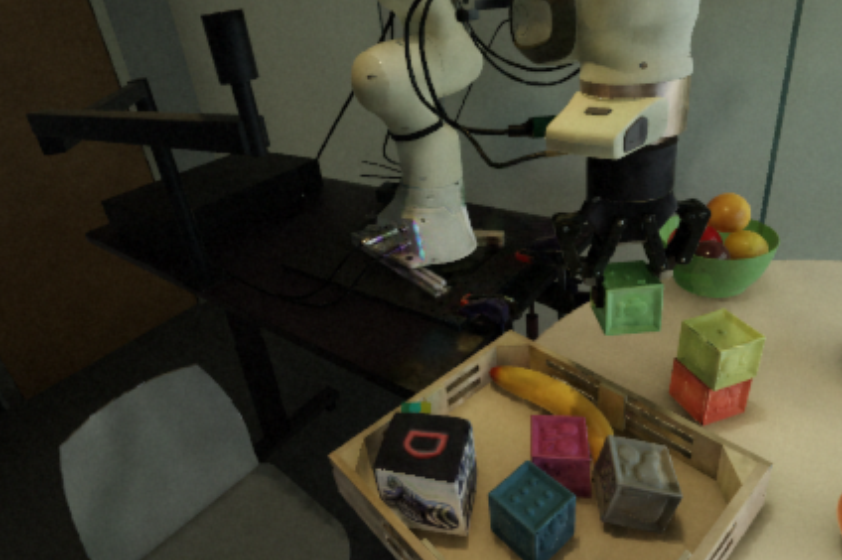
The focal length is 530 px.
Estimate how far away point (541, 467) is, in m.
0.514
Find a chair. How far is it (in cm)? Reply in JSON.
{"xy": [171, 459], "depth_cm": 126.5}
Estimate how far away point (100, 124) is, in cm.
49.5
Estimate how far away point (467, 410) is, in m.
0.640
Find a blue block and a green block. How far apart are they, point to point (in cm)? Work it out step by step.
Blue block: at (527, 515), depth ~ 45.5 cm
Green block: at (632, 314), depth ~ 52.5 cm
Difference across the image ~ 20.2 cm
Depth difference = 52.5 - 45.5 = 7.0 cm
Distance = sqrt(difference across the image**2 + depth difference**2) = sqrt(20.2**2 + 7.0**2) = 21.4 cm
